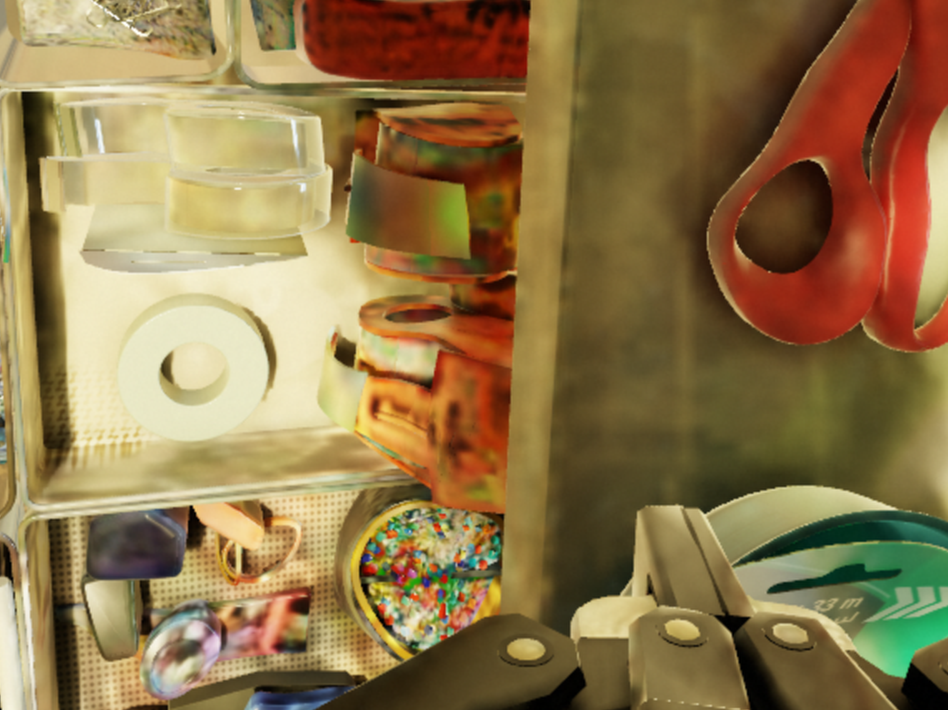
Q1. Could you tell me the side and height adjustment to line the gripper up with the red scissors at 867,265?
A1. 64 mm right / 33 mm up

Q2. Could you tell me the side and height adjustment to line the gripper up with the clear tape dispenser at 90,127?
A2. 171 mm left / 63 mm up

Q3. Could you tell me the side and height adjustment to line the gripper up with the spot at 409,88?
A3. 60 mm left / 77 mm up

